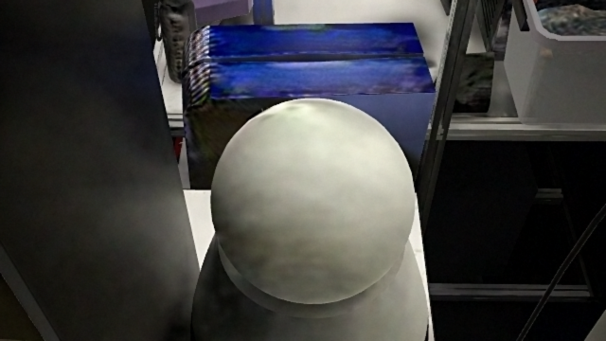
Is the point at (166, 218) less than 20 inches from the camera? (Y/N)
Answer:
N
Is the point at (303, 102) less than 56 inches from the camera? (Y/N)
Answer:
Y
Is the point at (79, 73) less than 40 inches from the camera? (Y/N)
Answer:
Y
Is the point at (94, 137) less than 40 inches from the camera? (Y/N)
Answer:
Y
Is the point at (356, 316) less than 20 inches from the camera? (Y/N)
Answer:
N
